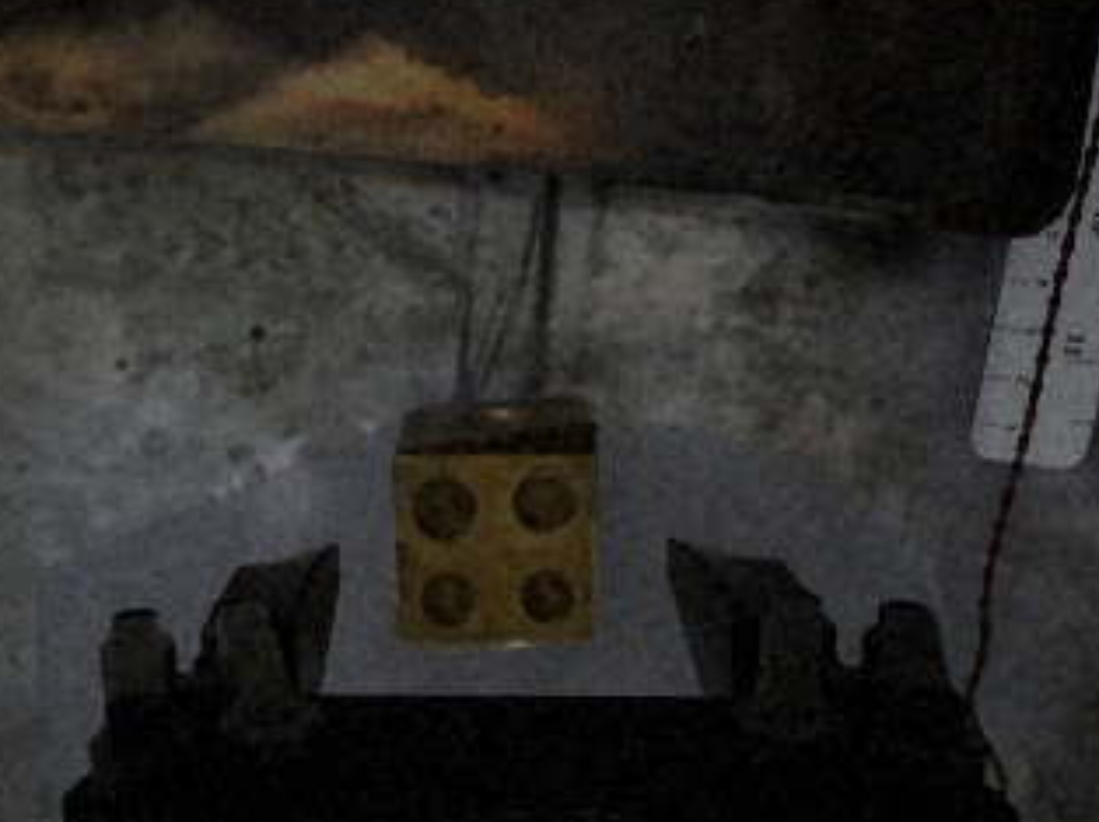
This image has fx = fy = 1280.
**Question:** What distance separates the brass dapping block at <460, 589> from the camera? Round it.
**Answer:** ~9 inches

**Question:** Would a ruler show the brass dapping block at <460, 589> as wider than 3.1 inches? Answer yes or no.
**Answer:** No

**Question:** Depth estimate for the ruler at <1069, 390>, please. Round it.
**Answer:** ~10 inches

